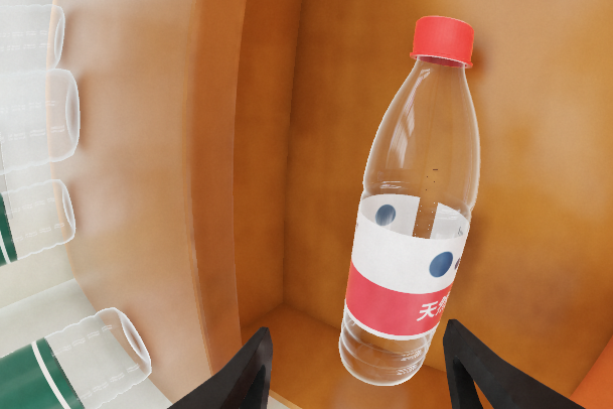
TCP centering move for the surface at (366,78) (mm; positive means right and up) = (9, 85)
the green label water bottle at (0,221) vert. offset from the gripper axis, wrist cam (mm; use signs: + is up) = 20
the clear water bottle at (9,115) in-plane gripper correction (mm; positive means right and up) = (-200, 98)
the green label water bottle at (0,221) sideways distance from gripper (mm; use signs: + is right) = -282
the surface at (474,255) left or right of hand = right
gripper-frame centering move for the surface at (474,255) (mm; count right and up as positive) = (79, -18)
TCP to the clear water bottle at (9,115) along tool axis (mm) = 32
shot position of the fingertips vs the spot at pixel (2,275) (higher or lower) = lower
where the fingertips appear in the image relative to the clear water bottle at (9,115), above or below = below
